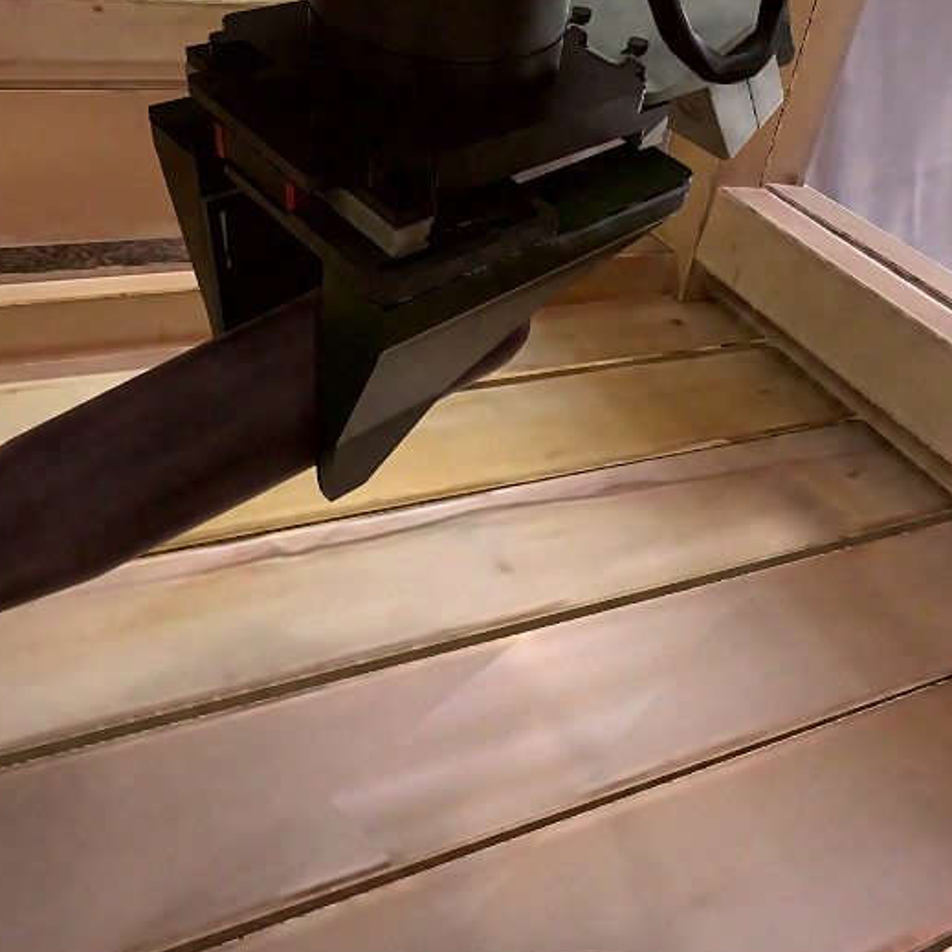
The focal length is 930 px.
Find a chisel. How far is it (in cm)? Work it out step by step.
Pixel: (222, 404)
Edges: (31, 428), (103, 573)
Size in the image = √((103 − 31)² + (573 − 428)²) = 162 px
True size ≈ 3.7 cm
Depth = focal length × true size / size in the image = 930 × 3.7 / 162 = 21.2 cm
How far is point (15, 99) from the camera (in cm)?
74.1
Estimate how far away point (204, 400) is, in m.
0.221
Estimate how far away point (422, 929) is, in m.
0.267
